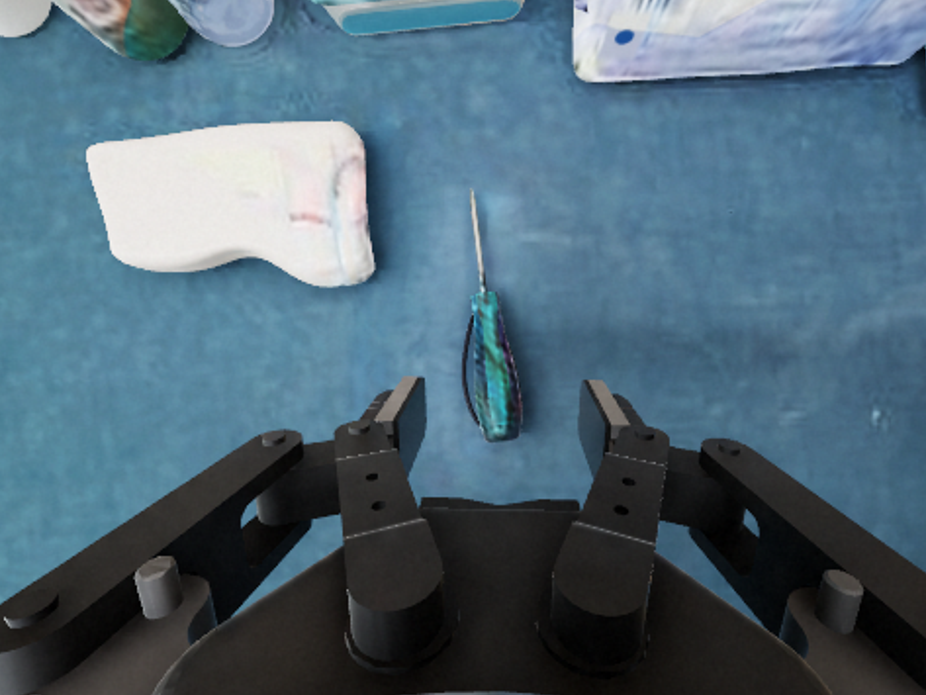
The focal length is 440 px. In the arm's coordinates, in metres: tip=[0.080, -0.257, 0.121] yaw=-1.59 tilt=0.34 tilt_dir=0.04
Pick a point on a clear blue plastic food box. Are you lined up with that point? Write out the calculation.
Clear blue plastic food box: pixel (476, 2)
Spot straight below the gripper: (506, 391)
Offset right in the image ~ -0.024 m
Offset up in the image ~ 0.236 m
Image right, in the arm's axes = (cos(yaw), sin(yaw)) = (cos(-1.59), sin(-1.59)) = (-0.019, -1.000)
Image up, in the arm's axes = (-sin(yaw), cos(yaw)) = (1.000, -0.019)
Move = offset right * image right + offset up * image up = -0.024 * (-0.019, -1.000) + 0.236 * (1.000, -0.019) = (0.236, 0.020) m
New position = tip + move = (0.080, -0.257) + (0.236, 0.020) = (0.316, -0.237) m
Distance to move = sqrt(0.236**2 + 0.020**2) = 0.237 m
Lined up (within 0.02 m)? 0.237 >= 0.02, so no
